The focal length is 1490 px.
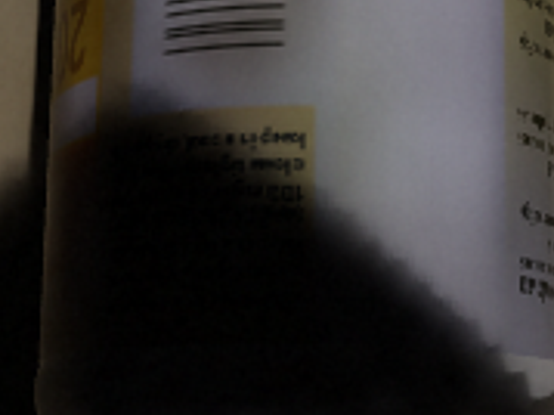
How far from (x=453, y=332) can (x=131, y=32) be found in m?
0.041

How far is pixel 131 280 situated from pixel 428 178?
0.093 feet

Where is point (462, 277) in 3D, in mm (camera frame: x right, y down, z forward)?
(17, 6, 134)

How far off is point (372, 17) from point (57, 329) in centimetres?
4.3

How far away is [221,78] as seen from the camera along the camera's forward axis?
0.446ft

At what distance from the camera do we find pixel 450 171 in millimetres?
136

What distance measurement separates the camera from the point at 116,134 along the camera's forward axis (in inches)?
5.55

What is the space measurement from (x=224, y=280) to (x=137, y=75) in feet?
0.072

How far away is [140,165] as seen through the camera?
0.453 ft

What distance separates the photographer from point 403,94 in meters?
0.135

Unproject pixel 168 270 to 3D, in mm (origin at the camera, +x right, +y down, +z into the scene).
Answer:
(-10, 6, 134)

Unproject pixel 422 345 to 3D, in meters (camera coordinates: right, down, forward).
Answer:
(0.013, 0.012, 0.131)

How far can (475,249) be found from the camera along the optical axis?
13.6cm

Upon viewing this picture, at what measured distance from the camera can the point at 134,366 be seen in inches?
5.28

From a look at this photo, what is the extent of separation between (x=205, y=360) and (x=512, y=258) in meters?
0.030

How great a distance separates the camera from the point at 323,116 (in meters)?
0.134

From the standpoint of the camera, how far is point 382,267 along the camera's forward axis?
0.132 m
